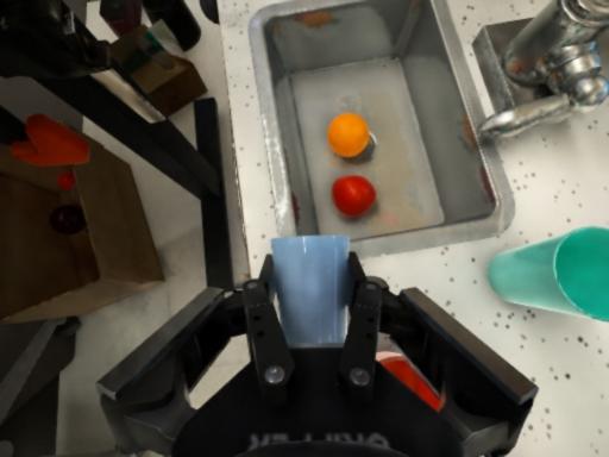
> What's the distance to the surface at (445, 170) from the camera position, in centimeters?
27.1 cm.
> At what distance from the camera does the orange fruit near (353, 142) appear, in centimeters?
26.8 cm.
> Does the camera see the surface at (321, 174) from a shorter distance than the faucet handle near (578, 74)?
No.
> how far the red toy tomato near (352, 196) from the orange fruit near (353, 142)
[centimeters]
5.6 cm.
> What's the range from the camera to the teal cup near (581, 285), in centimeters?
17.3 cm.
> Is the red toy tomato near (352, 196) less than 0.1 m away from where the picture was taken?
No.
